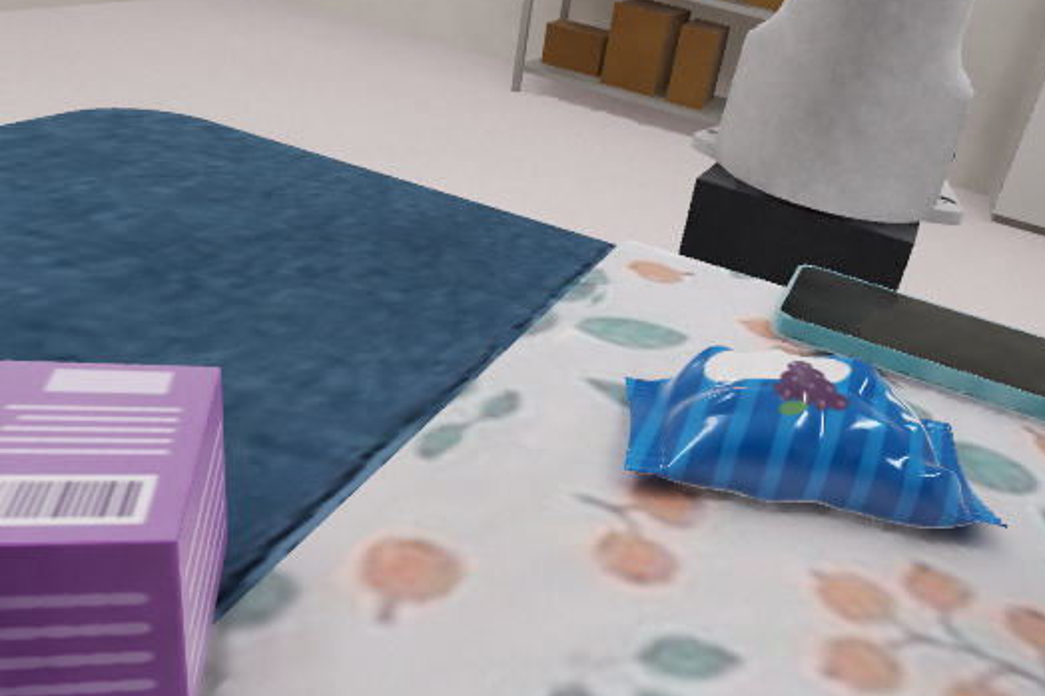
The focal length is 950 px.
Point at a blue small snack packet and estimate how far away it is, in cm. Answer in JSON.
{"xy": [830, 423], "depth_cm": 28.9}
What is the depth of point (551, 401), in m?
0.322
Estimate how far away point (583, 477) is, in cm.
28.6
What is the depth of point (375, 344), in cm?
33.6
